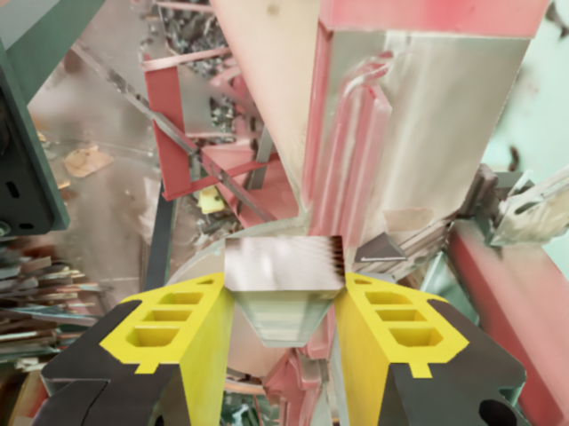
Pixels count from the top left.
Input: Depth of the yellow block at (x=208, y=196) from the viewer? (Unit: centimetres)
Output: About 136.8 cm
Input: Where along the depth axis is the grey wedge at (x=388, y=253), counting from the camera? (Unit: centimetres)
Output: About 39.3 cm
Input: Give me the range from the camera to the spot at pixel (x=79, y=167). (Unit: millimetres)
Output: About 1282 mm
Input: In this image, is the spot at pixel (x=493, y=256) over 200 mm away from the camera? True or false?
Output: True
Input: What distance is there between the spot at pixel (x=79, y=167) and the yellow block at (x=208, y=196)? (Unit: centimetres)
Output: About 40.8 cm
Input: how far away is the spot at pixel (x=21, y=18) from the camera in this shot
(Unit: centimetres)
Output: About 34.4 cm
